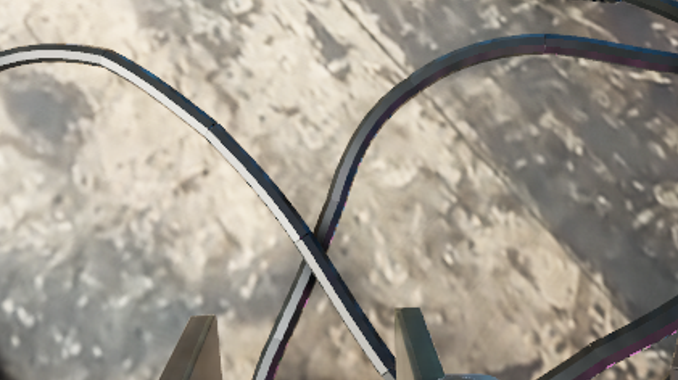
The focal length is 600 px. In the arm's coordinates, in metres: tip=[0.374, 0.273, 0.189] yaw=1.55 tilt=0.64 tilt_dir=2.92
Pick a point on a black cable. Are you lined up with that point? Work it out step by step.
Black cable: pixel (303, 242)
Going straight down, the gripper lands at: (287, 373)
Gap right in the picture ≈ 0.004 m
Gap up in the picture ≈ 0.040 m
Picture right, in the arm's axes = (cos(yaw), sin(yaw)) = (cos(1.55), sin(1.55)) = (0.021, 1.000)
Picture up, in the arm's axes = (-sin(yaw), cos(yaw)) = (-1.000, 0.021)
Move = gap right × picture right + gap up × picture up = 0.004 × (0.021, 1.000) + 0.040 × (-1.000, 0.021) = (-0.040, 0.005) m
New position = tip + move = (0.374, 0.273) + (-0.040, 0.005) = (0.334, 0.278) m
Distance to move = √((-0.040)² + 0.005²) = 0.040 m
Lined up (within 0.02 m)? 0.040 ≥ 0.02, so no
